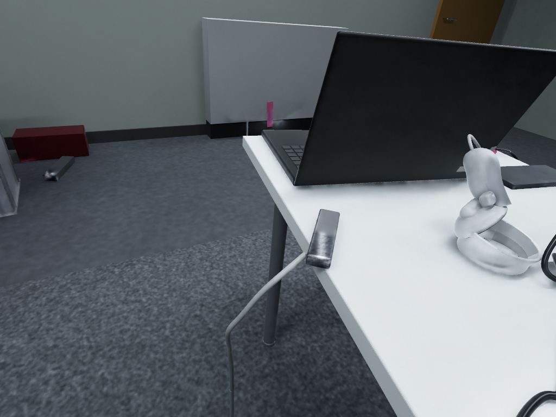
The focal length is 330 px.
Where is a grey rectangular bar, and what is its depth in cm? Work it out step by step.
Position in the image: (322, 235)
Edge pixels: (312, 236), (334, 241)
Size in pixels = √((334 − 312)² + (241 − 236)²) = 23 px
True size ≈ 2.8 cm
Depth = focal length × true size / size in pixels = 330 × 2.8 / 23 = 40.2 cm
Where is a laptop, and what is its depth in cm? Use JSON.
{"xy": [418, 134], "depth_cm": 51.0}
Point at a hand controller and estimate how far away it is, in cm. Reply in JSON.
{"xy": [470, 231], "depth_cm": 39.9}
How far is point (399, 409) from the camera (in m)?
0.264
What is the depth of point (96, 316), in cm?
117.6
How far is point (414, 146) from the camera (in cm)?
52.8
